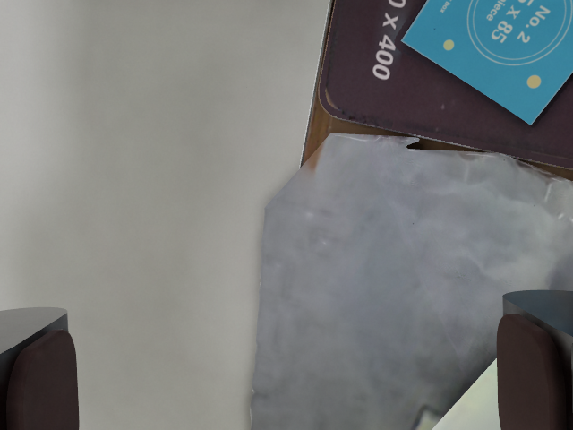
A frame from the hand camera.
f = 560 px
Identify the one closer to the camera: the dark desk mat located at (x=359, y=43) or the spot at pixel (x=167, y=178).
The dark desk mat located at (x=359, y=43).

Which is farther away in this picture, the spot at pixel (x=562, y=326) or the spot at pixel (x=406, y=91)?
The spot at pixel (x=406, y=91).

distance the spot at pixel (x=562, y=326) and the spot at pixel (x=406, y=91)
Report lengths in millimetres.
255 mm.

Work out how far the spot at pixel (x=182, y=296) is from the camera's viewpoint. Report lengths in millimetres.
419 mm.

how far away is the spot at pixel (x=29, y=365) from the camera in this shot
Report lengths in millimetres.
97 mm.

The spot at pixel (x=142, y=316): less than 200 mm from camera? Answer yes or no.
No.

Find the distance between the spot at pixel (x=483, y=10) and the camera. Report lengths in millimetres.
309 mm.

how far the spot at pixel (x=142, y=316) from the dark desk mat located at (x=359, y=43)
Report lengths in millimetres.
258 mm.

